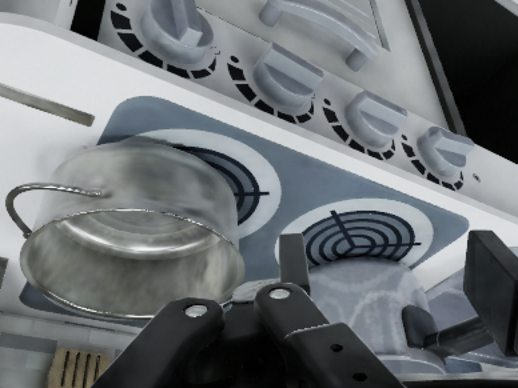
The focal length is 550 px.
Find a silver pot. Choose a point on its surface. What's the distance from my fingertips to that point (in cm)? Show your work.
Where the fingertips would meet: pixel (382, 256), depth ≈ 17.3 cm
Silver pot: pixel (115, 246), depth ≈ 37.3 cm
Ahead = object depth - fingertip depth = 37.3 - 17.3 = 20.0 cm
Right of the fingertips ≈ -15.1 cm
Down from the fingertips ≈ 0.6 cm
Total distance = √(ahead² + right² + down²) = √(20.0² + (-15.1)² + 0.6²) = 25.1 cm
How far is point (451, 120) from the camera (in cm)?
47.4
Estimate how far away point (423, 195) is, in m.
0.366
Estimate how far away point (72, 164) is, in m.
0.290
